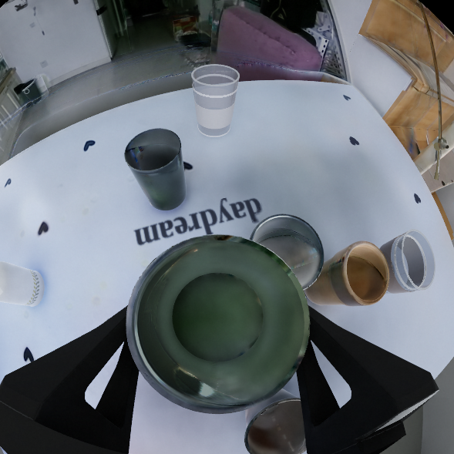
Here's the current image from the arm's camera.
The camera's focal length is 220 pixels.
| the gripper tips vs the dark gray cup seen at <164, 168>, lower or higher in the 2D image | lower |
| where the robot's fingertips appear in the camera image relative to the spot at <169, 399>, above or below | above |
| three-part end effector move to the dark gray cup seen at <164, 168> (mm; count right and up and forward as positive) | [-57, 43, 164] |
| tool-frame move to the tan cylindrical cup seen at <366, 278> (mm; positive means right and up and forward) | [187, -66, 102] |
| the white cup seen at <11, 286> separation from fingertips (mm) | 308 |
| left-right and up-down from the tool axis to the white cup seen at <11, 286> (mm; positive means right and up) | [-287, -75] |
